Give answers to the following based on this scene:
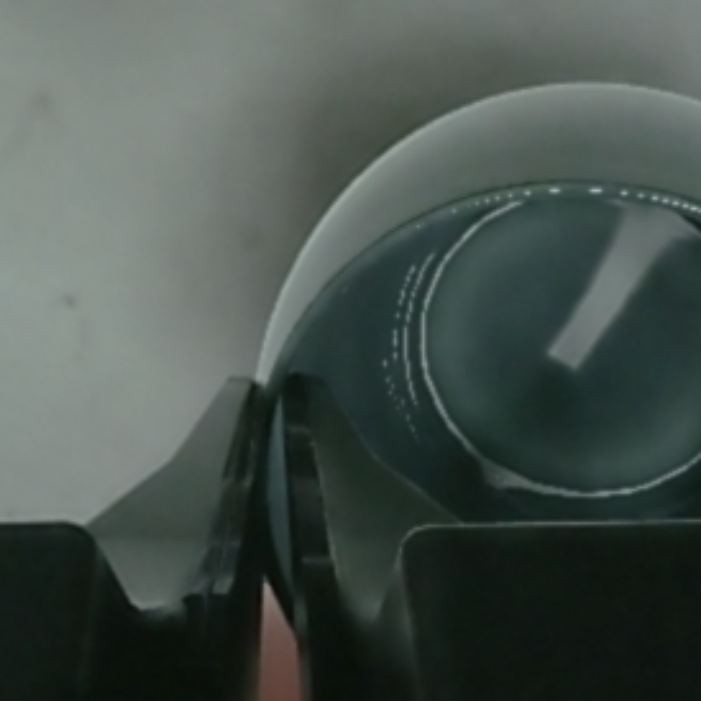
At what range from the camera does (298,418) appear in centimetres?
13.6

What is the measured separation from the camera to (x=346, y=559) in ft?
0.287

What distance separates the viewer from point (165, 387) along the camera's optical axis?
0.244m

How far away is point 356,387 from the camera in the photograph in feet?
0.697

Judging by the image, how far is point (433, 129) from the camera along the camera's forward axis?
0.531ft

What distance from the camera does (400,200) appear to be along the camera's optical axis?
0.138 meters

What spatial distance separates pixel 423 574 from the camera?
0.041m

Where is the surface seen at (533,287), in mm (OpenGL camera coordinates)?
(34, 12, -209)

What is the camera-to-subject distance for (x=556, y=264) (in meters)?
0.207

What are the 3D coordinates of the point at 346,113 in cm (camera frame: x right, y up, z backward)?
(-0.1, 4.6, -21.5)

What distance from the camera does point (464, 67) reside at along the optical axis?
20.8 cm

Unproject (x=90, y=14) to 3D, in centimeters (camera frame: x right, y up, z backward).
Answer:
(-5.1, 6.7, -21.4)
